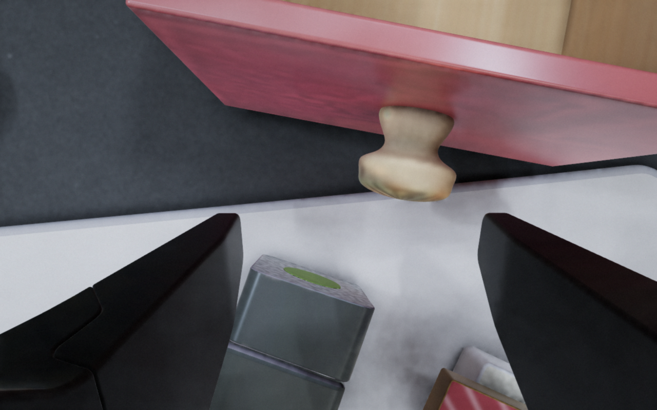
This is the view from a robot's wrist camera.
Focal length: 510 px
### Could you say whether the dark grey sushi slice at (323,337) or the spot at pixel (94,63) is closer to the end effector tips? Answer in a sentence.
Of the two candidates, the dark grey sushi slice at (323,337) and the spot at pixel (94,63), the one nearest the TCP is the dark grey sushi slice at (323,337).

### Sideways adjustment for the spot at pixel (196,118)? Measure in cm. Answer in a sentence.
The left/right gap between the gripper fingers and the spot at pixel (196,118) measures 5.3 cm to the left.

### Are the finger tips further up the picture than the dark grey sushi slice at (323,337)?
Yes.

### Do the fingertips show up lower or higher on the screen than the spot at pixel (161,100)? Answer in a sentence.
The fingertips are lower in the shot.

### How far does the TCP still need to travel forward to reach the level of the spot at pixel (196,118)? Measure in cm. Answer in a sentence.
The forward offset of the spot at pixel (196,118) from the gripper's fingertips along the tool axis is 8.9 cm.

